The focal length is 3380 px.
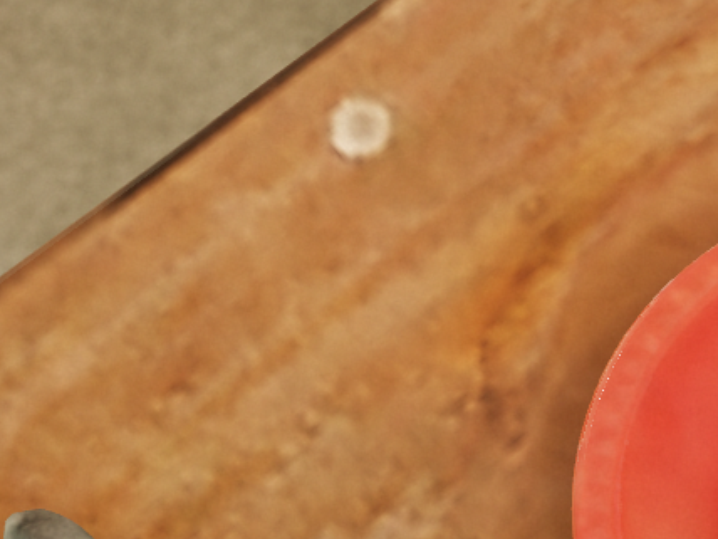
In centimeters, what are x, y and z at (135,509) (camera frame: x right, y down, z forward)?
(-5.3, 5.7, 80.3)

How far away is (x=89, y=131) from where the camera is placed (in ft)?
5.589

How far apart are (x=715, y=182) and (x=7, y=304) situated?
0.573 feet

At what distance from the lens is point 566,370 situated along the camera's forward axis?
0.803 m

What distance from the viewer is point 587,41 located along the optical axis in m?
0.835

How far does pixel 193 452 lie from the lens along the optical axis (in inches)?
31.77

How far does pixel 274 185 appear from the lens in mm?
831

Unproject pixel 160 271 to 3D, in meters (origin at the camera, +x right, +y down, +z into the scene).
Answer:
(-0.048, 0.000, 0.826)

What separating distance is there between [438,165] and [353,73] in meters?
0.033

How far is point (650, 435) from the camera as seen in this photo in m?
0.751

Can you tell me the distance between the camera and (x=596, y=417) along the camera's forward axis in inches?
29.35

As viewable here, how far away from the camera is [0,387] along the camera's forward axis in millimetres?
819

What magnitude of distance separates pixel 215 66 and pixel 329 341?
0.906 m

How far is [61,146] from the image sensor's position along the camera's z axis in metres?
1.702

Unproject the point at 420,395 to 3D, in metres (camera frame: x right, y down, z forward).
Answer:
(0.015, 0.030, 0.805)
